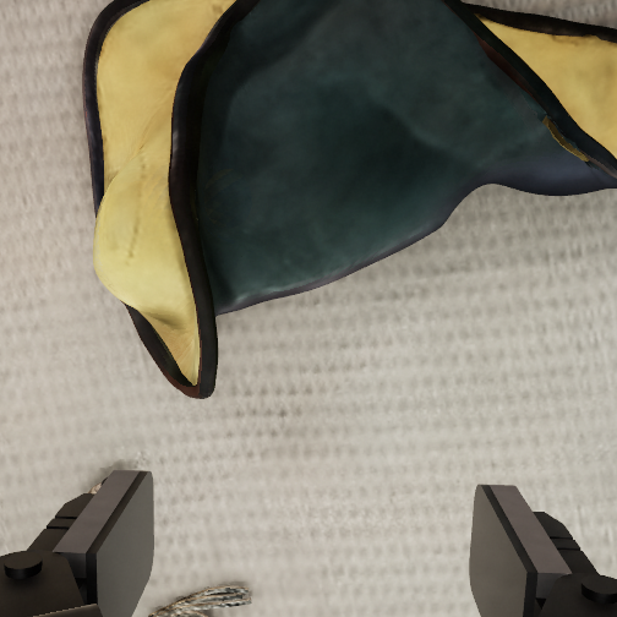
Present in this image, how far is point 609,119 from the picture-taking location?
35.4 cm

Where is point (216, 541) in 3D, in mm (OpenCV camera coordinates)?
(-49, 124, 412)

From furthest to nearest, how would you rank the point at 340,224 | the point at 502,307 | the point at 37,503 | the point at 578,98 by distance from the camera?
the point at 37,503 > the point at 502,307 > the point at 578,98 > the point at 340,224

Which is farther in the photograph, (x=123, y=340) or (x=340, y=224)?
(x=123, y=340)

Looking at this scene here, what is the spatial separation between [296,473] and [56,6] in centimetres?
25.7

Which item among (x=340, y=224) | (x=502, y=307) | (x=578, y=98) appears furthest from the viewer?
(x=502, y=307)

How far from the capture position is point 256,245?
324 millimetres

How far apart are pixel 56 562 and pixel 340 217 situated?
240mm

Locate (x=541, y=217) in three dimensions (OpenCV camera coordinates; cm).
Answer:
(11.2, -4.4, 37.8)

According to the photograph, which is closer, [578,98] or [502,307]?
[578,98]

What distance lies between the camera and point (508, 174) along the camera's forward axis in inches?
12.34

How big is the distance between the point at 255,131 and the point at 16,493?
0.763ft

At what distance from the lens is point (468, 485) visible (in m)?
0.40

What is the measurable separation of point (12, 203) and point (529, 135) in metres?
0.25

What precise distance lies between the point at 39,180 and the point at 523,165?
23.2 centimetres

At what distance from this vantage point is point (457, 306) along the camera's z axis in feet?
1.27

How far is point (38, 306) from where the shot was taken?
0.40 metres

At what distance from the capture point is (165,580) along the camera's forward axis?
417mm

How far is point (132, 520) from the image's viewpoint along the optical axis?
13.5 cm

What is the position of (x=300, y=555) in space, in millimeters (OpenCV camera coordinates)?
(-4, 131, 410)

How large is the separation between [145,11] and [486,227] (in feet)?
0.62

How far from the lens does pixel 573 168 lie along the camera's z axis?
0.30 metres
